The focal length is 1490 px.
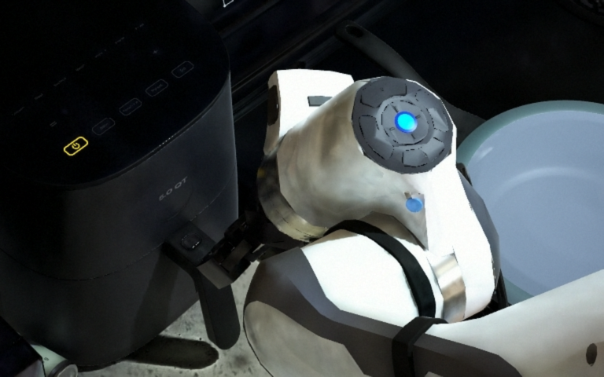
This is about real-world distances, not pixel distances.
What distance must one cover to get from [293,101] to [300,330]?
222mm

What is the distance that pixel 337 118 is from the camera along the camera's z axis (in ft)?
3.180

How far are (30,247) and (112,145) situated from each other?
13.2 centimetres

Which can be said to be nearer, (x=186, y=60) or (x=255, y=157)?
(x=186, y=60)

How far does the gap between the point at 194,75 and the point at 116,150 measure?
111mm

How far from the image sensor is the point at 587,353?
0.800m

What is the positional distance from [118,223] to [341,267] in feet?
1.408

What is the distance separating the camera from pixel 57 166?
4.250 feet

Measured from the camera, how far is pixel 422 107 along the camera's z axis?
97.1cm

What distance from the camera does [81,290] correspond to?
1.398 meters

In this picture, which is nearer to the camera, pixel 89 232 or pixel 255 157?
pixel 89 232

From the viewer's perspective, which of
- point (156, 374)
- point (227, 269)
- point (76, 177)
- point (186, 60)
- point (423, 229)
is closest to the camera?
point (423, 229)

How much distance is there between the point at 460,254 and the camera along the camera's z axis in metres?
0.986

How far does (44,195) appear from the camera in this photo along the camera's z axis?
1.296 m

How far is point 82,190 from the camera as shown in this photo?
4.240ft

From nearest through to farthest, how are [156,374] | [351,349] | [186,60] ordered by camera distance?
1. [351,349]
2. [186,60]
3. [156,374]

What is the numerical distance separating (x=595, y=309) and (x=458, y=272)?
18.7 cm

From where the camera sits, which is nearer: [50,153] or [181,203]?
[50,153]

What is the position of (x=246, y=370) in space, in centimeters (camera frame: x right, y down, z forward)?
(-5.6, 18.4, 151.0)

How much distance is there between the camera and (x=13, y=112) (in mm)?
1327

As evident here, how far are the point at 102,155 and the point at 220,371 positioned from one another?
30.8cm

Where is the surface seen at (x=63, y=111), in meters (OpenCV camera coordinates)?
(-0.213, -0.068, 1.331)

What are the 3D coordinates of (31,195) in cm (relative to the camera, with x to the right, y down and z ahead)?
(-23.6, 0.7, 130.3)
